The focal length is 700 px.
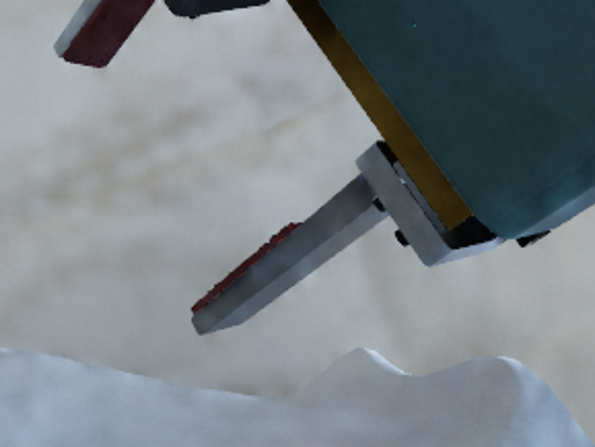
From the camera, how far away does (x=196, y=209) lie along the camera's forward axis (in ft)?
1.39

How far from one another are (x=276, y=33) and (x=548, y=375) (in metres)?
0.28

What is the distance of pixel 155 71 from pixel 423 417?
1.049 ft

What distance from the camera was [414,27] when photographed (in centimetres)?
12.9

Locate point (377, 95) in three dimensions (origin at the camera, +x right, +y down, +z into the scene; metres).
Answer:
(0.016, -0.026, 0.139)

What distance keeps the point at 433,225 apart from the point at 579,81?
0.04 metres

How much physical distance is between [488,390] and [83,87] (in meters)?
0.33

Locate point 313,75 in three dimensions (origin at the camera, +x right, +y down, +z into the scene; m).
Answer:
(0.011, -0.103, 0.478)

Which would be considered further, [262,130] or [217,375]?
[262,130]

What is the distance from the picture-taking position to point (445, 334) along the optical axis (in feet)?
1.38

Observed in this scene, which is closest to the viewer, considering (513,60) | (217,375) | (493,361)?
(513,60)

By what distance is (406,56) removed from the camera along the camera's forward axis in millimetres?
131

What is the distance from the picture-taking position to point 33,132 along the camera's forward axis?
1.390ft

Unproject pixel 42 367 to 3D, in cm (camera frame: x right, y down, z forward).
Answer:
(-9.6, 5.4, 26.2)

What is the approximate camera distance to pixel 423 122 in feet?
0.43

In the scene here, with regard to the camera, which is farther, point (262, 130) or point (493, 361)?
point (262, 130)

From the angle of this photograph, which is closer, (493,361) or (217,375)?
(493,361)

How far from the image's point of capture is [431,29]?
127 mm

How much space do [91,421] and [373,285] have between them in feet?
0.74

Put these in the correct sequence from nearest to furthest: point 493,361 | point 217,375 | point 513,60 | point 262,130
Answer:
point 513,60 < point 493,361 < point 217,375 < point 262,130

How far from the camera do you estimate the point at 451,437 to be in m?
0.19

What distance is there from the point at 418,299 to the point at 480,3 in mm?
317

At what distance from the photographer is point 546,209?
124 millimetres
